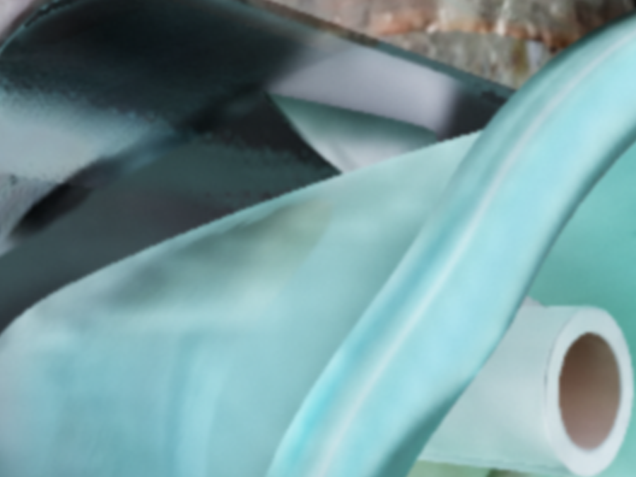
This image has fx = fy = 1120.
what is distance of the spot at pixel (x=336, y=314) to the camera Around 214 mm
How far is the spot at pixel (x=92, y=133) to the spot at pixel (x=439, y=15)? Around 138 mm
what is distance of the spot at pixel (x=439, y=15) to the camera Around 398 mm
